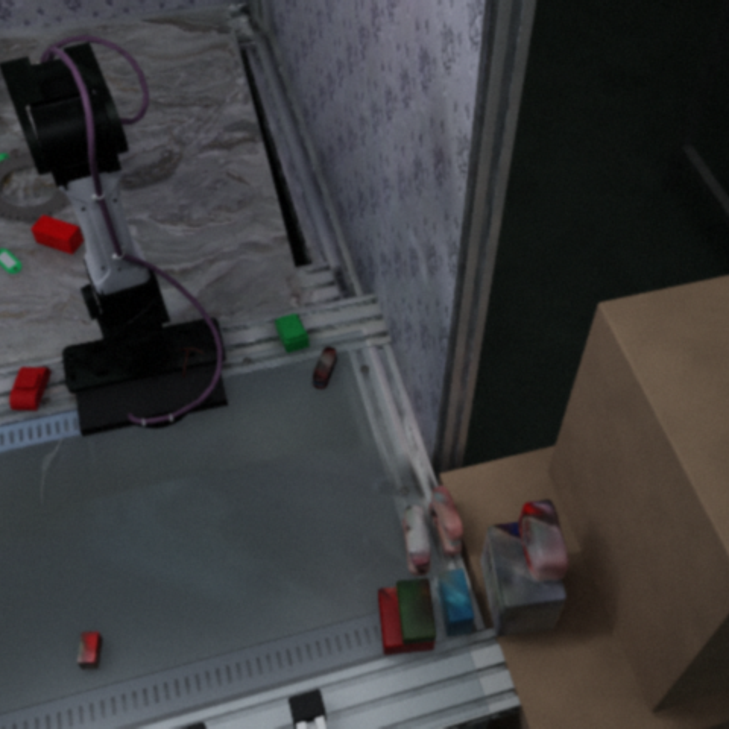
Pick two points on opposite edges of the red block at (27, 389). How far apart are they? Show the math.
True size ≈ 5.9 cm
Edge pixels: (21, 409), (36, 367)
Apparent size = sqrt((36 - 21)^2 + (409 - 367)^2) = 45 px
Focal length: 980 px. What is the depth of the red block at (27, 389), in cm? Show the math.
Depth = focal length * true size / apparent size = 980 * 5.9 / 45 = 128.5 cm
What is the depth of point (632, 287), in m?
2.440
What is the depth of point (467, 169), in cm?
83.1
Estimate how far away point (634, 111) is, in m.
2.842
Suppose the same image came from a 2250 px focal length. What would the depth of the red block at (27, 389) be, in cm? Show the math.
Depth = focal length * true size / apparent size = 2250 * 5.9 / 45 = 295.0 cm
